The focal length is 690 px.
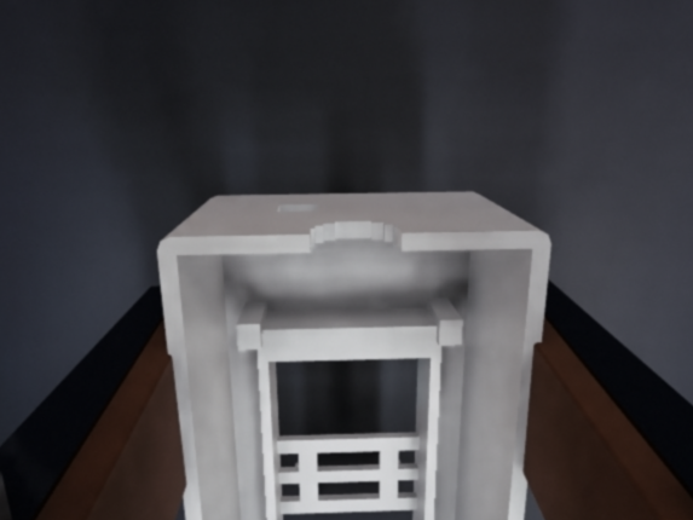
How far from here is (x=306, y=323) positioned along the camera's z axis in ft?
0.27

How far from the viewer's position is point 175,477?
0.07m

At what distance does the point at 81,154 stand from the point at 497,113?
70 millimetres

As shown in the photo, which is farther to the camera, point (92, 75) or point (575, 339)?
point (92, 75)

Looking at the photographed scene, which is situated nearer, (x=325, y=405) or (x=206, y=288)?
(x=206, y=288)

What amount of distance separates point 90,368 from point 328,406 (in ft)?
0.25

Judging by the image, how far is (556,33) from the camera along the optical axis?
4.48 inches

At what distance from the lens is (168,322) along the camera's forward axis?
6.5 centimetres

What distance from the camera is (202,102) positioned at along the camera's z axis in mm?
116

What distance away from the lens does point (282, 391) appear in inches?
5.14

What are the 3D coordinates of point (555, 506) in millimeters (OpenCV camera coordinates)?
(19, 22, 60)

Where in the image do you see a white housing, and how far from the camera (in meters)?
[469,498], 0.088 meters

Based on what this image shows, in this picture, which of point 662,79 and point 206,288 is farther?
point 662,79

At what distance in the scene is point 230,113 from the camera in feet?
0.38

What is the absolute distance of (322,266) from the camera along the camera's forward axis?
0.280ft

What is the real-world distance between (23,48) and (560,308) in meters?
0.09

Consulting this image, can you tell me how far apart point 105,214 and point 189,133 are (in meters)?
0.02

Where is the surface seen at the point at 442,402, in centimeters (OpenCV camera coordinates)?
(1.3, 1.9, 9.1)
